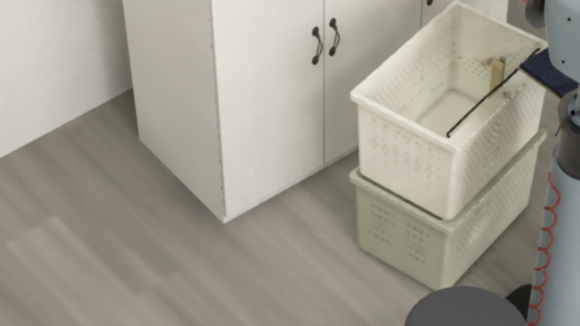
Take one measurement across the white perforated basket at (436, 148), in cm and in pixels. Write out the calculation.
Actual size ≈ 61.5 cm
Edge pixels: (374, 181), (525, 31)
Size in pixels = √((525 − 374)² + (181 − 31)²) = 213 px
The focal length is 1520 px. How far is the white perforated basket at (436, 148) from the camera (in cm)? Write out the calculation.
Depth = focal length × actual size / size in pixels = 1520 × 61.5 / 213 = 438.9 cm
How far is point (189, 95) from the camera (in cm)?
452.9
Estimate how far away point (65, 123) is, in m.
5.10
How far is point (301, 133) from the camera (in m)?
4.72
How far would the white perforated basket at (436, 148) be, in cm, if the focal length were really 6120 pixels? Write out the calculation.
Depth = focal length × actual size / size in pixels = 6120 × 61.5 / 213 = 1767.0 cm
